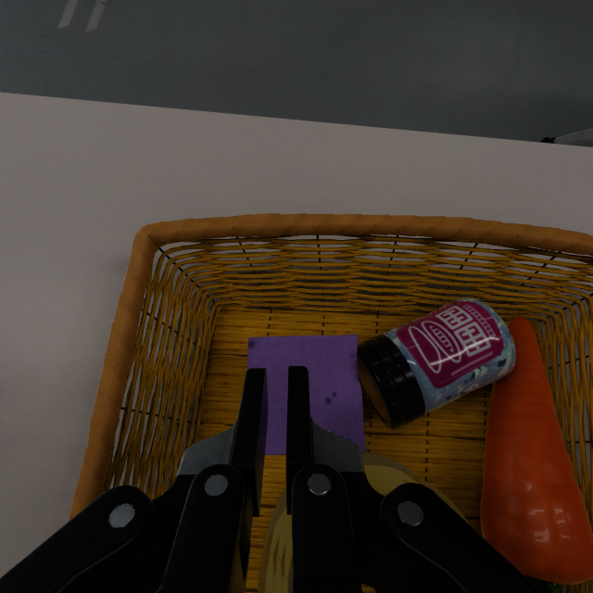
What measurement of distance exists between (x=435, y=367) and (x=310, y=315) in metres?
0.092

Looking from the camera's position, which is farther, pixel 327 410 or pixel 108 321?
pixel 108 321

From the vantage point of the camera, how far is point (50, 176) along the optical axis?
0.948 ft

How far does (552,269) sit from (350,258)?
0.118 m

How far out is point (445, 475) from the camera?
0.756ft

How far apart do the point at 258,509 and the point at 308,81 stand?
1365mm

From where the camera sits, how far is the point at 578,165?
29.2cm

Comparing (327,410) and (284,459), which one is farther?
(284,459)

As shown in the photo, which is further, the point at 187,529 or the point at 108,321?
the point at 108,321

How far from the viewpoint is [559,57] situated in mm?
1249

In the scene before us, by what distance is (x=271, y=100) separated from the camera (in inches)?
47.44

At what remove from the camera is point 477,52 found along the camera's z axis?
1.254 metres

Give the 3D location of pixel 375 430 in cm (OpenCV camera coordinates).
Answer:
(5.1, 8.6, 23.7)

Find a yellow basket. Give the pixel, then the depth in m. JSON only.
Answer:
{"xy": [235, 331], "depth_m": 0.254}

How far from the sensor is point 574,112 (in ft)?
3.917

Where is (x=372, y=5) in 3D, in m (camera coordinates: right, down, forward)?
(0.270, -1.028, 1.306)

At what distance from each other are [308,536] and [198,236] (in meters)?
0.164

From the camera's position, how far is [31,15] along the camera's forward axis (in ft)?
4.246
